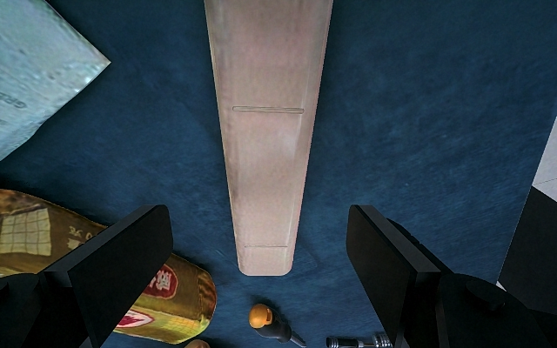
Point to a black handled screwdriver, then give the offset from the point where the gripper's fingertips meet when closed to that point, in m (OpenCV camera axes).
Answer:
(271,327), offset (0.000, 0.155, 0.157)

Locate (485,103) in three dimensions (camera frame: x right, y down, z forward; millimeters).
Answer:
(112, -38, 114)

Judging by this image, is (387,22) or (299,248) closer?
(387,22)

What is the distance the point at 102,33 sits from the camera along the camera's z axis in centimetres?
9.0

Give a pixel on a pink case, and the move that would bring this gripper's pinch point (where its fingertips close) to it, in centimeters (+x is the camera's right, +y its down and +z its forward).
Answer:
(267, 192), offset (0.2, -1.0, 3.2)

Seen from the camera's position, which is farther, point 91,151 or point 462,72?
point 91,151

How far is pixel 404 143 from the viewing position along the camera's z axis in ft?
0.418

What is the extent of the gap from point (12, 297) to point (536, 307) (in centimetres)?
69.5

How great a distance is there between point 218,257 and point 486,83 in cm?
22.2

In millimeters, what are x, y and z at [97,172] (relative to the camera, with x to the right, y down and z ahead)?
(-116, -1, 134)

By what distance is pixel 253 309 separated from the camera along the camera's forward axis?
23.8cm

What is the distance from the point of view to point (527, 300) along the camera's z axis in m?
0.419

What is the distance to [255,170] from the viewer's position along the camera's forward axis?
10.6 cm

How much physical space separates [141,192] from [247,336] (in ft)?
1.006

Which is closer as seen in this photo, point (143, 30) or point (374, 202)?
point (143, 30)

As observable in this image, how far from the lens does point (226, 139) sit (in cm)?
9.7

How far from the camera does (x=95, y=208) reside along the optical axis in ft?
0.502

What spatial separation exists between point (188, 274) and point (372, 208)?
175 mm

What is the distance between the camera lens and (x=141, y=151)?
0.413 feet
